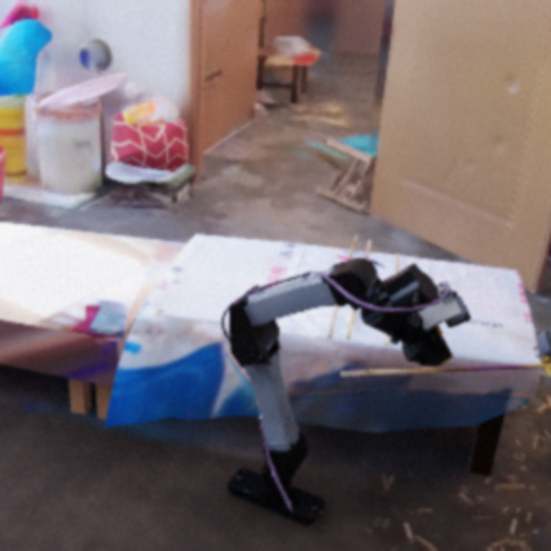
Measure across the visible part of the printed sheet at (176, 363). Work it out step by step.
Actual size ~ 21.8 cm
Edge pixels: (176, 317), (176, 416)
Size in the image = 416 - 317 = 99 px
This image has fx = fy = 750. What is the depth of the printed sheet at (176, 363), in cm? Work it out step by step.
Depth = focal length * actual size / size in the image = 750 * 21.8 / 99 = 165.2 cm
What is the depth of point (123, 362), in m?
1.61
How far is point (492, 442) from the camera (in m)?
1.63
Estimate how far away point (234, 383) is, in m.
1.63
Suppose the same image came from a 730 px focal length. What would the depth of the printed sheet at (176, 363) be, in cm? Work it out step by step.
Depth = focal length * actual size / size in the image = 730 * 21.8 / 99 = 160.7 cm
